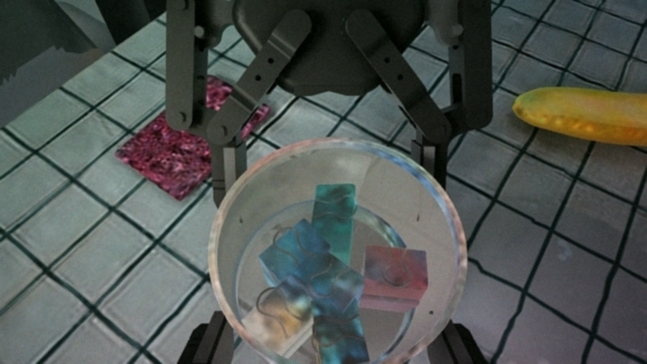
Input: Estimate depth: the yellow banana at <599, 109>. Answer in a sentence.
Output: That's 11 inches.
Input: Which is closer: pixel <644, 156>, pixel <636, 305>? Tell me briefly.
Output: Should be pixel <636, 305>.
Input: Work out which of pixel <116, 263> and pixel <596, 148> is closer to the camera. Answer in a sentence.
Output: Pixel <116, 263> is nearer.
